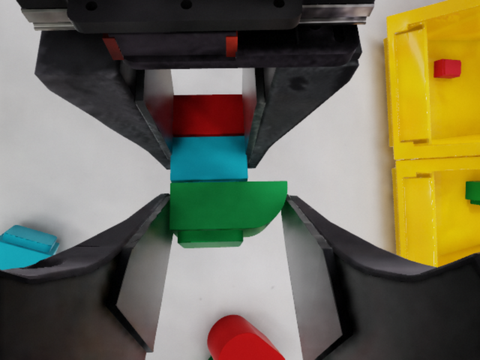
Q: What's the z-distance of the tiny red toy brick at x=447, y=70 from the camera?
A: ~33.0 cm.
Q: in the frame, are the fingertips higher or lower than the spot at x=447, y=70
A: Lower.
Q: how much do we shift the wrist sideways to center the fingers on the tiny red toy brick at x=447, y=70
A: 20.6 cm to the right.
